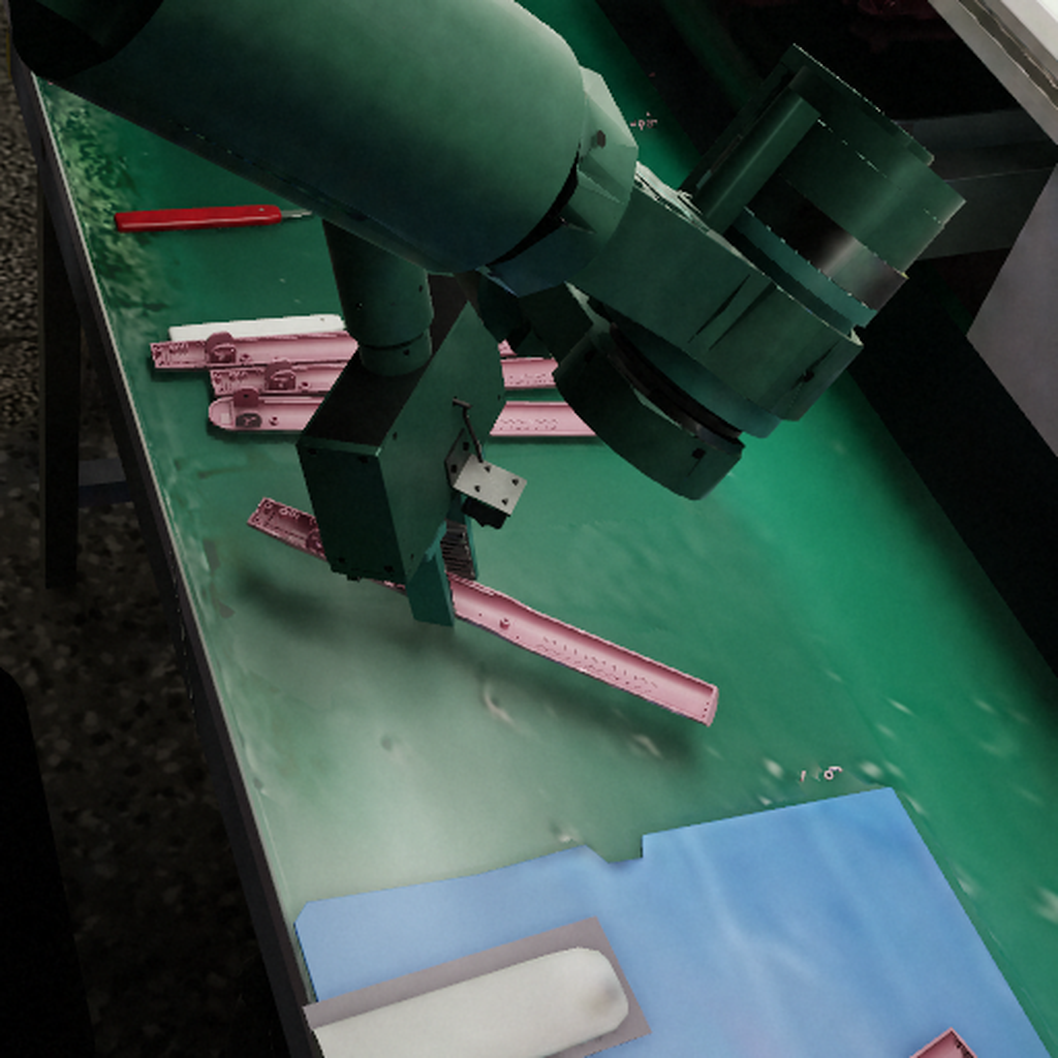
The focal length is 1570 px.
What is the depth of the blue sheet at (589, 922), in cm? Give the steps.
True size ≈ 37.5 cm
Edges: (293, 922), (970, 922)
Size in the image = 970 − 293 = 677 px
Distance from the camera = focal length × true size / size in the image = 1570 × 37.5 / 677 = 87.0 cm
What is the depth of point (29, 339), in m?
2.295
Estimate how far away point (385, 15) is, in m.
0.318
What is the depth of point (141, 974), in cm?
170.1
